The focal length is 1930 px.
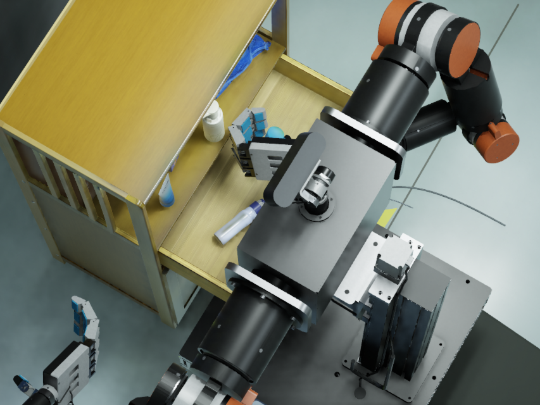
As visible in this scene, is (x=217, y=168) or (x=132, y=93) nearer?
(x=132, y=93)

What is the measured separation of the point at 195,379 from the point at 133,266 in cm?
84.1

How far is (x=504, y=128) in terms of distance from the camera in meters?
4.090

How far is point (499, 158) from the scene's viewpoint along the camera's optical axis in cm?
413.3

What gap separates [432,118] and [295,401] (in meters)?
0.812

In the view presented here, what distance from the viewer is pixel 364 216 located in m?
3.733

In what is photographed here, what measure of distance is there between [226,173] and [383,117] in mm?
696

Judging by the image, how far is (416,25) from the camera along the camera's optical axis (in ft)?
12.740

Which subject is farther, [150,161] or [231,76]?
[231,76]

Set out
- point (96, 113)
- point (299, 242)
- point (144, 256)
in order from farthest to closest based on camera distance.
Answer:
1. point (144, 256)
2. point (96, 113)
3. point (299, 242)

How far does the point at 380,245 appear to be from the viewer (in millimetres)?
3995

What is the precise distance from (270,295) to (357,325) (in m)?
0.894

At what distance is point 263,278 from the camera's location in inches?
147.78

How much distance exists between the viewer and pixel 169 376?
145.35 inches

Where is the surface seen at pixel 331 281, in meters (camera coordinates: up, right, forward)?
(-0.154, 0.120, 3.789)

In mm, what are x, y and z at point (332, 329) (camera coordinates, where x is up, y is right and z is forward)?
(-300, 148, 4571)

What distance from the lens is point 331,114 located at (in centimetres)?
380.0

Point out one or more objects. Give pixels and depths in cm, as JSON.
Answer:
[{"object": "white pump bottle", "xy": [212, 135], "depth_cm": 427.7}]
